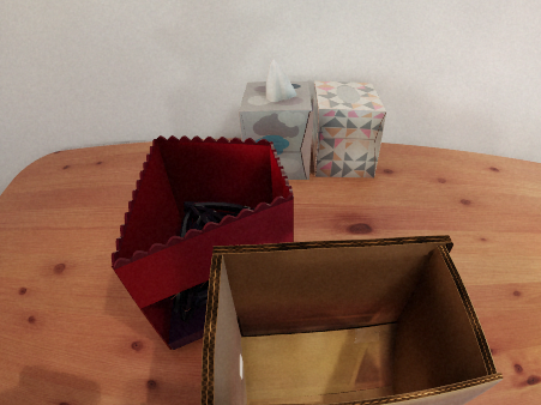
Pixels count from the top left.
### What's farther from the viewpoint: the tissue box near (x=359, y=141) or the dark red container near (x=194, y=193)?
It's the tissue box.

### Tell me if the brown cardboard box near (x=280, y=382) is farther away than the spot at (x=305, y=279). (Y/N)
Y.

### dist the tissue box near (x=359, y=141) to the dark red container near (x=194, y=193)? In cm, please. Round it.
About 25cm.

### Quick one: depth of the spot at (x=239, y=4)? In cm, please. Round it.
Looks like 48cm.

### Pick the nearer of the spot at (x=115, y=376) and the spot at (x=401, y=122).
The spot at (x=115, y=376).

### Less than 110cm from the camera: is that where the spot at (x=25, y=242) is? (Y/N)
Y.

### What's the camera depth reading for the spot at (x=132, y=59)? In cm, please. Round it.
The depth is 55cm.

